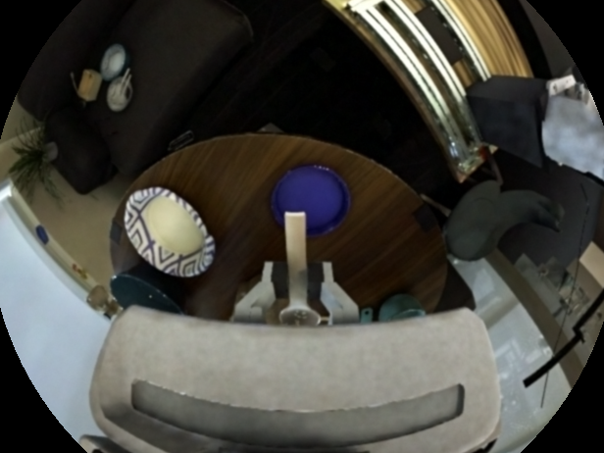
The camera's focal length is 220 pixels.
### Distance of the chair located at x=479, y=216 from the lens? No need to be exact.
102 centimetres

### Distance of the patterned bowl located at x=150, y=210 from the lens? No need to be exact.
28 centimetres

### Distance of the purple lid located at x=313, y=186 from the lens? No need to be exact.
26 centimetres

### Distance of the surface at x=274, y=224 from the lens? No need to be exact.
29 centimetres

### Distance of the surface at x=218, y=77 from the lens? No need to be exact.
100 centimetres

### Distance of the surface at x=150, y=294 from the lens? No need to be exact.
38 centimetres

